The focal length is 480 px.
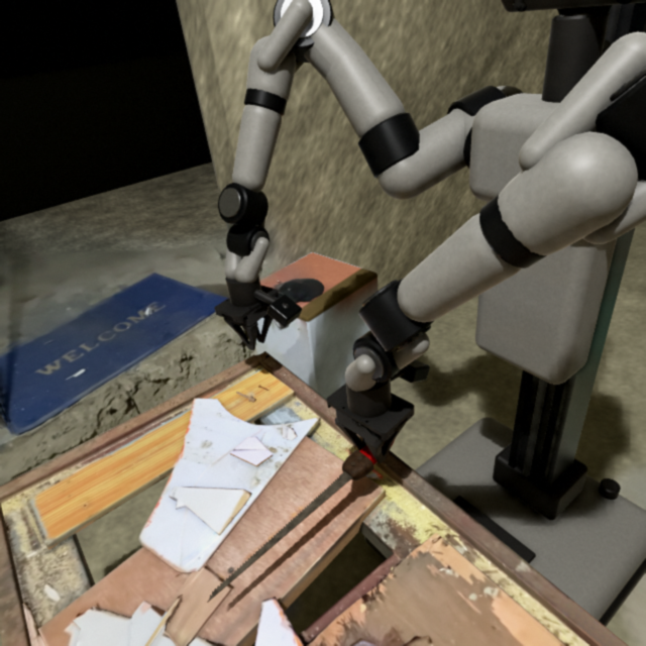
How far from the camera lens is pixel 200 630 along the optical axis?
0.580 m

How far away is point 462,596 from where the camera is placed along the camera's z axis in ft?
1.941

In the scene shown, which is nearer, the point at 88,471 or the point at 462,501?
the point at 88,471

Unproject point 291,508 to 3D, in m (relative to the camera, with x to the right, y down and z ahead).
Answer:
(-0.047, 0.272, 0.710)

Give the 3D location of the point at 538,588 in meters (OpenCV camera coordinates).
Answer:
(0.259, 0.320, 0.582)

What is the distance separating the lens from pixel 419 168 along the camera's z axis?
0.703 metres

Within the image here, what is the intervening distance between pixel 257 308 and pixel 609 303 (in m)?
0.609

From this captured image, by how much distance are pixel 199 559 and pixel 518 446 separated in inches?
28.23

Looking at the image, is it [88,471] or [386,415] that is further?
[88,471]

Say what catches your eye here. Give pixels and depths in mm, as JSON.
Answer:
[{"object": "blue welcome mat", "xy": [66, 371], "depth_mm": 1621}, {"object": "small brown wood offcut", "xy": [191, 623], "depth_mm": 582}, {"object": "orange wood grain plank", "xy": [48, 510], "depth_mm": 754}, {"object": "white scrap", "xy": [215, 512], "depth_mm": 707}, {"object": "pointed scrap", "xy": [252, 452], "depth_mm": 796}]

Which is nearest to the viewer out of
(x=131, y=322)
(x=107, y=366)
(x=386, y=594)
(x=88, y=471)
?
(x=386, y=594)

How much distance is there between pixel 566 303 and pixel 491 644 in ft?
1.446

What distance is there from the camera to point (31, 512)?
29.69 inches

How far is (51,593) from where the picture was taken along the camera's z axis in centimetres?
65.5

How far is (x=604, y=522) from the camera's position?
105.3 centimetres

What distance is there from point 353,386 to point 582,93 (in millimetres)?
371

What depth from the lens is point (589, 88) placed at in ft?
1.089

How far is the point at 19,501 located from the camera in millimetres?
791
